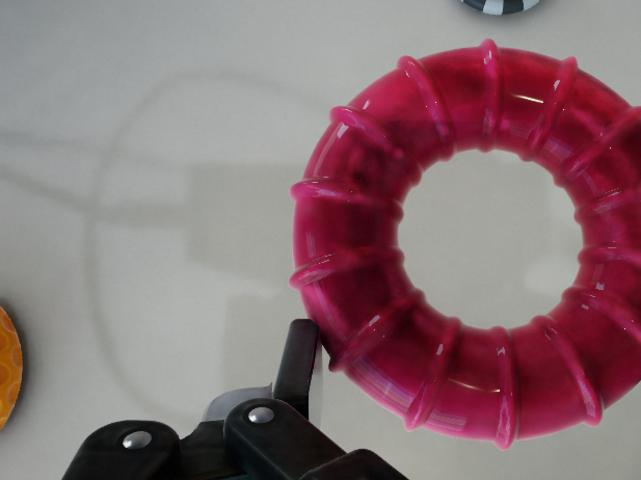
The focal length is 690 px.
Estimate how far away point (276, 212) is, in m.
0.332
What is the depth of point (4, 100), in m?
0.337
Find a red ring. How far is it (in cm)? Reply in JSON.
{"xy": [527, 94], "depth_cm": 15.8}
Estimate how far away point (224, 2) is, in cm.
35.2
